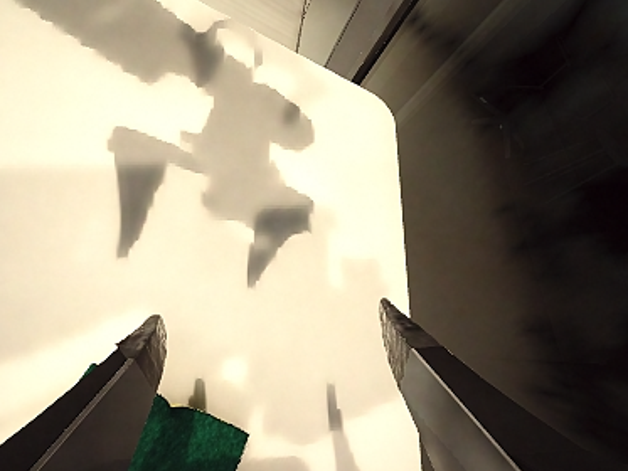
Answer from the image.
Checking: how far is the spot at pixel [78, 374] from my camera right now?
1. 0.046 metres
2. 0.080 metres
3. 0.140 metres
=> 3. 0.140 metres
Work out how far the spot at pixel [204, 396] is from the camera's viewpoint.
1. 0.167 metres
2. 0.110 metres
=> 1. 0.167 metres
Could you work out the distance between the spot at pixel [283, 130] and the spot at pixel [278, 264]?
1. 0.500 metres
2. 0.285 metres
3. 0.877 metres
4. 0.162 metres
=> 4. 0.162 metres
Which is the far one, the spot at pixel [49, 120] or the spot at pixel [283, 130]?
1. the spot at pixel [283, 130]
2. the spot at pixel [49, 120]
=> 1. the spot at pixel [283, 130]
